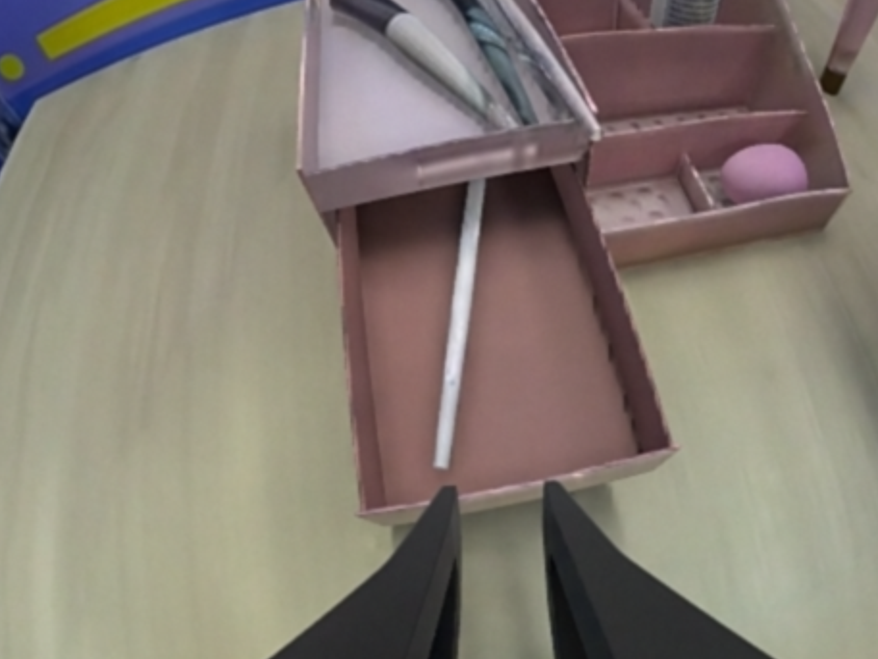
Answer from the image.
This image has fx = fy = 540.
Question: For alignment with the pink cosmetic tube at [865, 6], is a left correction of the hand required?
Answer: No

Question: Along the gripper's pointing direction, would the pink cosmetic tube at [865, 6] lie beyond a 100 mm advance?
Answer: Yes

Question: what's the side-to-side gap from the fingers to the point at [387, 228]
Answer: The left-right offset of the point at [387, 228] with respect to the end effector is 43 mm to the left.

Question: How far forward, along the gripper's axis, is the point at [474, 407] from the tips of the jaws?
Answer: Depth-wise, along the approach, the point at [474, 407] lies in front of the fingers by 72 mm.

